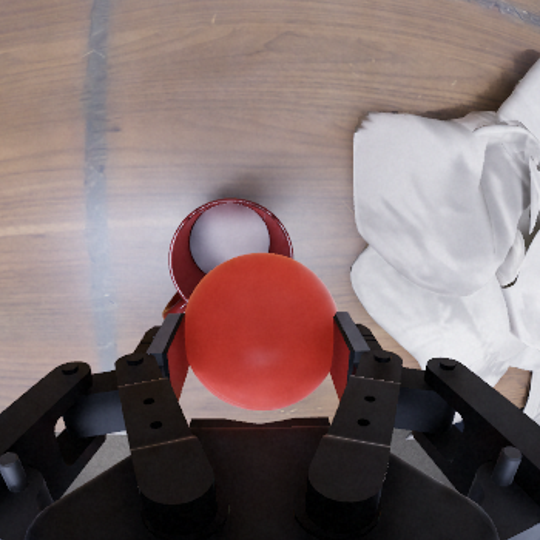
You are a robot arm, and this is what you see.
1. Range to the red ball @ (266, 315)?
~13.0cm
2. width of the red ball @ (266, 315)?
~5.2cm
